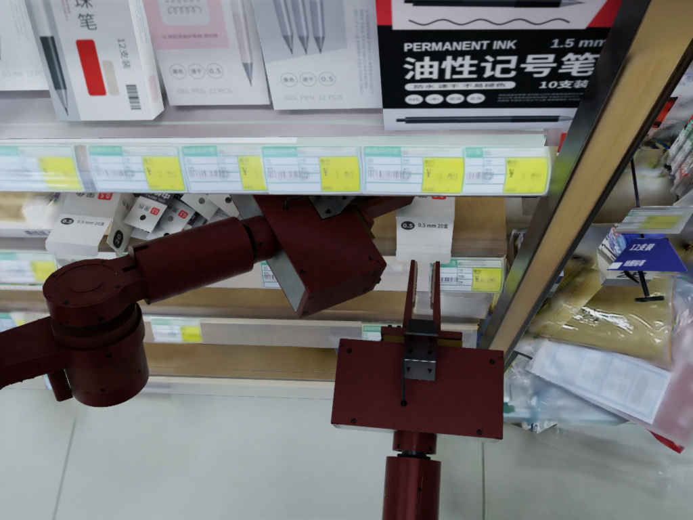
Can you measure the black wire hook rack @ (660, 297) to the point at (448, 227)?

33.6 centimeters

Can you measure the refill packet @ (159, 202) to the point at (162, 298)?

20.6 centimeters

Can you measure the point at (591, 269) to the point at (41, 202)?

85.0 centimeters

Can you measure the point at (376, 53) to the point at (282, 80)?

6.7 centimeters

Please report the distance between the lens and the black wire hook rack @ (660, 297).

76.2 centimeters

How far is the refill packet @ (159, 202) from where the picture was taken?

64.9 centimeters

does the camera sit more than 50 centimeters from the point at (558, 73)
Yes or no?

no

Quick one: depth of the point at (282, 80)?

42.8 centimeters

